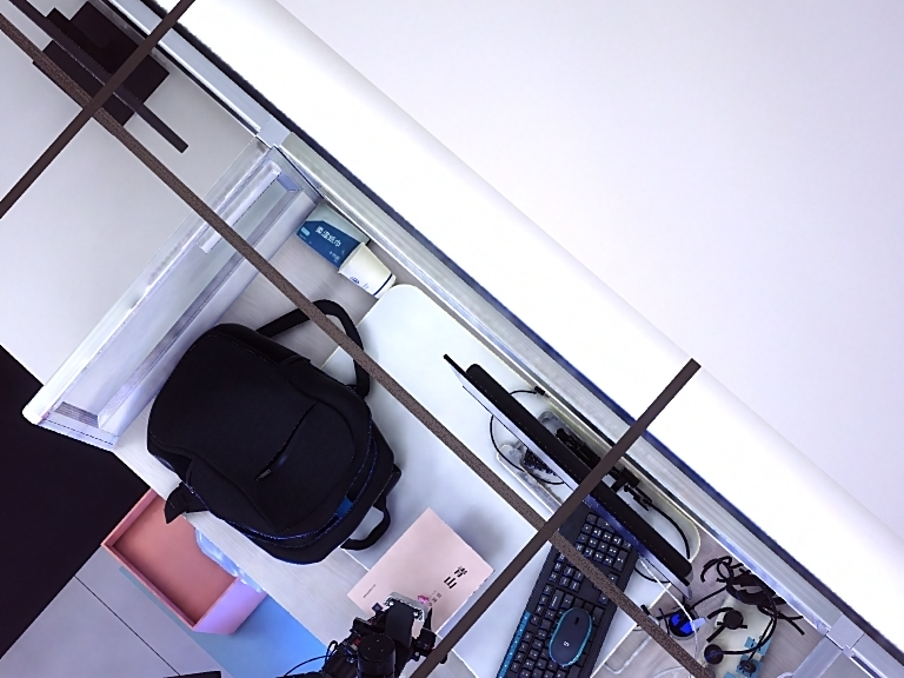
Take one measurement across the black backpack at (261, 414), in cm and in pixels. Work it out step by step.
True size ≈ 46.4 cm
Edge pixels: (238, 323), (301, 564)
Apparent size = sqrt((301 - 238)^2 + (564 - 323)^2) = 249 px
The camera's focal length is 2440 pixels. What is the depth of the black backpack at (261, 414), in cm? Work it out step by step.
Depth = focal length * true size / apparent size = 2440 * 46.4 / 249 = 454.7 cm
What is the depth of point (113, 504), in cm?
529.2
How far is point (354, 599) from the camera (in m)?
4.294
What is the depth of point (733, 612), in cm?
428.4
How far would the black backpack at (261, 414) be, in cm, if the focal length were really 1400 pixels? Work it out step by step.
Depth = focal length * true size / apparent size = 1400 * 46.4 / 249 = 260.9 cm
